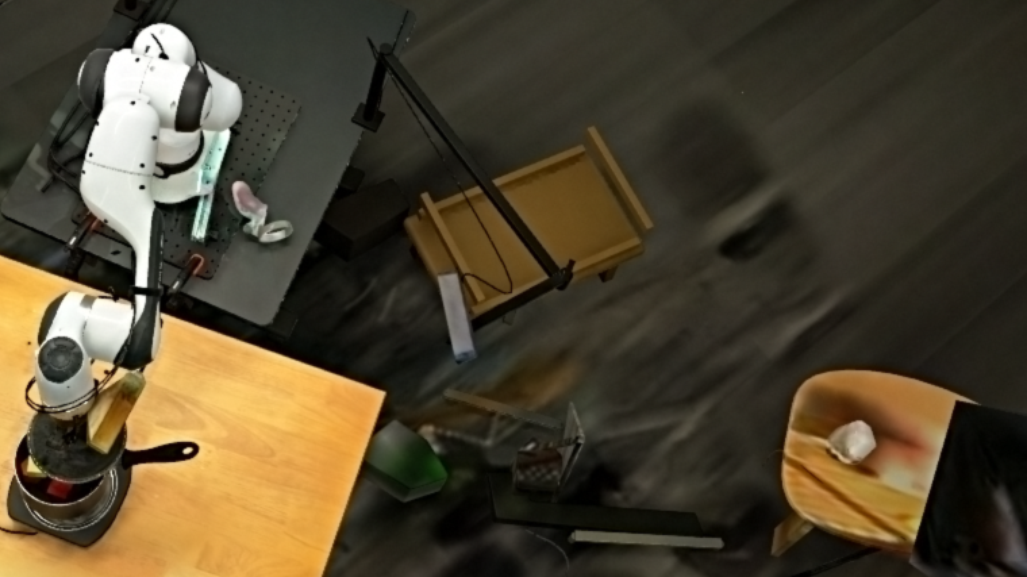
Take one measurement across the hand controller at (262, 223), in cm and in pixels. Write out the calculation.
True span ≈ 12.7 cm
Endpoints: (233, 197), (280, 239)
Apparent span = √((280 - 233)² + (239 - 197)²) = 63 px
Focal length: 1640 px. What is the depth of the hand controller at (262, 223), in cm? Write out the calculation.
Depth = focal length × true span / apparent span = 1640 × 12.7 / 63 = 330.6 cm
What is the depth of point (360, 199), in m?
4.083
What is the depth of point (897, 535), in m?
3.574
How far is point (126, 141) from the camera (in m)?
2.560
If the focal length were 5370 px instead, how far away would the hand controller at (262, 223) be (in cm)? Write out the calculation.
Depth = focal length × true span / apparent span = 5370 × 12.7 / 63 = 1082.5 cm
